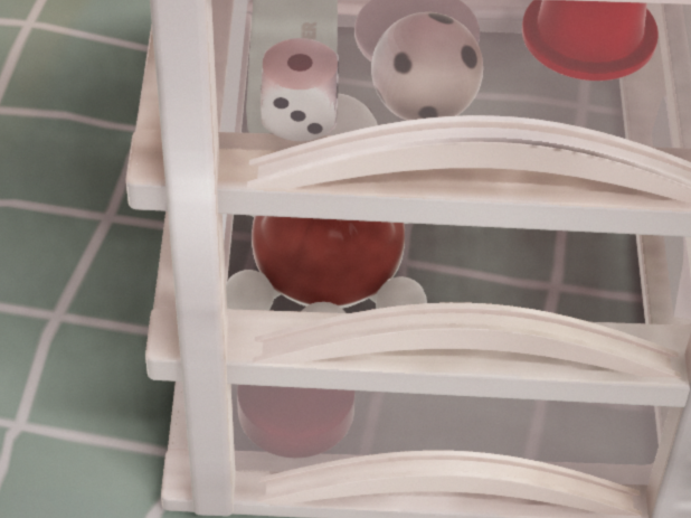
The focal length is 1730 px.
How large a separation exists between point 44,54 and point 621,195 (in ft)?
0.897

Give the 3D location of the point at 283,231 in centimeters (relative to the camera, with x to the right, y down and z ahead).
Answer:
(-1.8, -0.8, 49.0)

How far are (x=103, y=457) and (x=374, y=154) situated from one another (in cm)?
15.9

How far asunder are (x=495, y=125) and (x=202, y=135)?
6.1cm

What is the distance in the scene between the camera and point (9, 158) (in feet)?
1.806

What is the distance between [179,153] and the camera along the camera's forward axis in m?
0.355

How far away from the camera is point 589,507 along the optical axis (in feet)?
1.503

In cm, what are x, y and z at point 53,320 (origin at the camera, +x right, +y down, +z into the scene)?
(-8.6, 1.8, 50.8)

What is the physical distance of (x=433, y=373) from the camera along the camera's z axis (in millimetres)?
413

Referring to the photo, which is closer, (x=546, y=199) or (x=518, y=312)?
(x=546, y=199)

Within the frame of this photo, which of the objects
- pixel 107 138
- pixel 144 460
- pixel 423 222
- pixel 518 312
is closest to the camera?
pixel 423 222

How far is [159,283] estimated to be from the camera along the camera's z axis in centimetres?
43.1

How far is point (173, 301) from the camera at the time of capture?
42.7 centimetres

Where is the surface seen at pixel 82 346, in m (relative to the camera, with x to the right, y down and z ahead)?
(-0.077, 0.025, 0.502)

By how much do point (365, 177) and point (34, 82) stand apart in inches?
9.22

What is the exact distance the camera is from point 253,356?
415 millimetres

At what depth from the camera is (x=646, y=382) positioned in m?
0.413

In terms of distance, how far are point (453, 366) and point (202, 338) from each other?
61 mm

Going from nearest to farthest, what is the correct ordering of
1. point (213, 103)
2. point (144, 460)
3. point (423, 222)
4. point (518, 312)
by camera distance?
1. point (213, 103)
2. point (423, 222)
3. point (518, 312)
4. point (144, 460)

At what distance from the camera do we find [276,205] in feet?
1.214

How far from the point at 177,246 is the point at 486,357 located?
0.279 ft

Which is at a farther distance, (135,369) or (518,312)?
(135,369)
